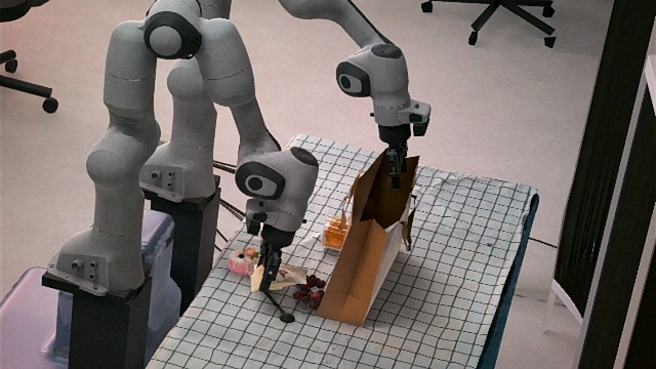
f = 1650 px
What is the depth value of the dark red grapes at (299,294) (m)? Digits only.

3.85

How far does the camera sit from pixel (601,204) (m)? Digits only.

4.76

Judging from the image, how far is the dark red grapes at (299,294) from the brown paper bag at (384,204) (m)? Digits only.

0.37

the camera and pixel (86,265) less than 1.5 metres apart? True or false?

False

What distance separates the brown paper bag at (384,204) from the camera (m)? Digits only.

4.07

Judging from the image, how far is pixel (218,52) from pixel (601,206) (m)? Digits only.

1.66

